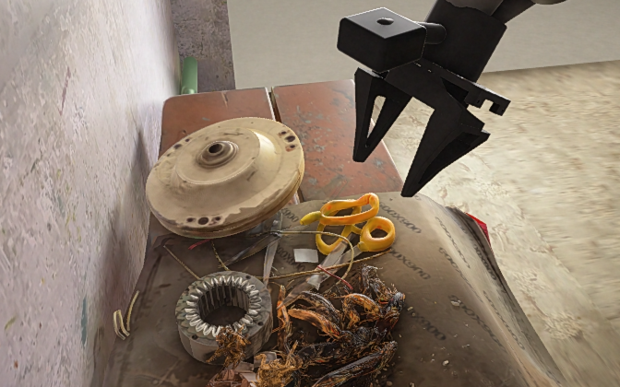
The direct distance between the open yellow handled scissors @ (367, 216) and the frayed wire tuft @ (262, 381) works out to 32.3 cm.
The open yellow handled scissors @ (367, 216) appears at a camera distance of 64.0 cm.
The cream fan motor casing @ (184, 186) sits 63.3 cm from the camera.
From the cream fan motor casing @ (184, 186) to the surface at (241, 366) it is 23.1 cm.
